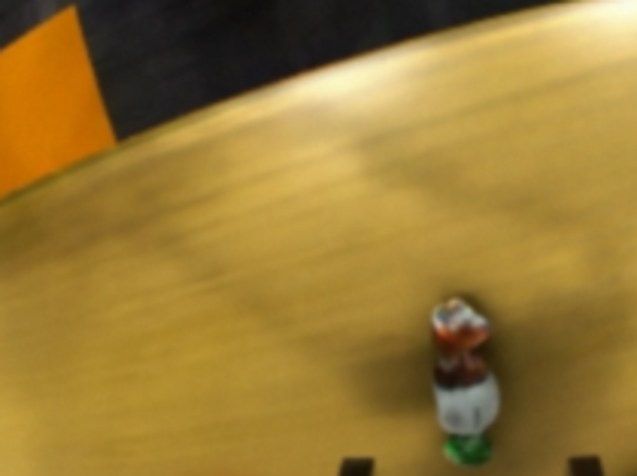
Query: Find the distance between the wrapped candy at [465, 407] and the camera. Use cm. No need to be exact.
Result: 15 cm.
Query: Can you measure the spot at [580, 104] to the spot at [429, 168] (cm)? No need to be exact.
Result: 4 cm.
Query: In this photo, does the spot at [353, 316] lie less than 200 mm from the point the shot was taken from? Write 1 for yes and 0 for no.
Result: 1
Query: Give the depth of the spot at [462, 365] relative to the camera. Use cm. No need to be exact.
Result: 15 cm.
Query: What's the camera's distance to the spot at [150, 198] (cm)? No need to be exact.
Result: 17 cm.
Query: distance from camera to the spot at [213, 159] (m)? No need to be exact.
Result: 0.16 m.
